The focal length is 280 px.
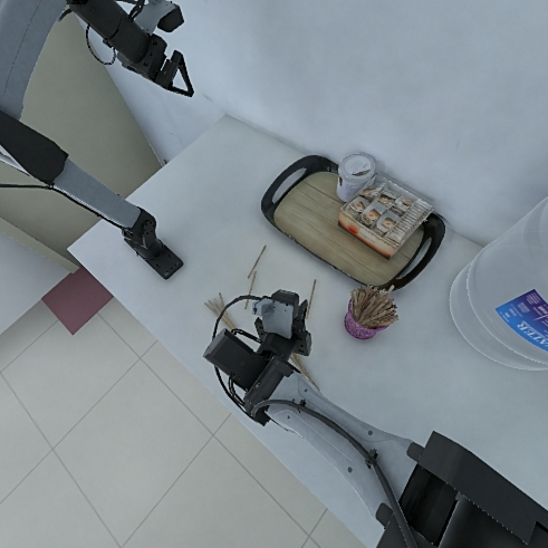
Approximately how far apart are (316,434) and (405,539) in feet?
0.352

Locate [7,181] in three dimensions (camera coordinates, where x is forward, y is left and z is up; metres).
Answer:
(1.330, 1.254, 0.427)

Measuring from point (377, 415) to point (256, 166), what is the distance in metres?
0.769

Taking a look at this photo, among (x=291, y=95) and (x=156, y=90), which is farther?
(x=156, y=90)

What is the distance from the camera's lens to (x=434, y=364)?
23.54 inches

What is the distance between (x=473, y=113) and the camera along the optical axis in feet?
1.733

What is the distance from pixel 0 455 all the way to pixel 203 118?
194.8 cm

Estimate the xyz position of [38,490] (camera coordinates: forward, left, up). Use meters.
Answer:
(1.288, 1.157, -1.069)

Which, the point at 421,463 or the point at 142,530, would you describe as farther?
the point at 142,530

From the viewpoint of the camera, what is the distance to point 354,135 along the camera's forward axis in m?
0.734

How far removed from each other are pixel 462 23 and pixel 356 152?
32.3 centimetres

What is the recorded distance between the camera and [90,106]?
1442 mm

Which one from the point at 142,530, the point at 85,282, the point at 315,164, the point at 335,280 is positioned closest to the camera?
the point at 335,280

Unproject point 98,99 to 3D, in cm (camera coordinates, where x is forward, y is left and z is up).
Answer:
(145.4, 88.2, 86.7)

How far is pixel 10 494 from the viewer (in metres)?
1.289

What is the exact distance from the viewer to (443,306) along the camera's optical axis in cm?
65.3

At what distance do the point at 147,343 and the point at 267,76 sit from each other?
141.5cm

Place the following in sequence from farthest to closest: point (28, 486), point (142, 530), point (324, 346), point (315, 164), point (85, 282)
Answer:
point (85, 282), point (28, 486), point (142, 530), point (315, 164), point (324, 346)

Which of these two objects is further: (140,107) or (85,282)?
(85,282)

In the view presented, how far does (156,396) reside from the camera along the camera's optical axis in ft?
4.720

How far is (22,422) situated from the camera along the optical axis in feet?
4.718

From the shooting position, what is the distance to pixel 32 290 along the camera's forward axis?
1.701 metres

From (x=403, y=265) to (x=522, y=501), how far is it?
57.8cm
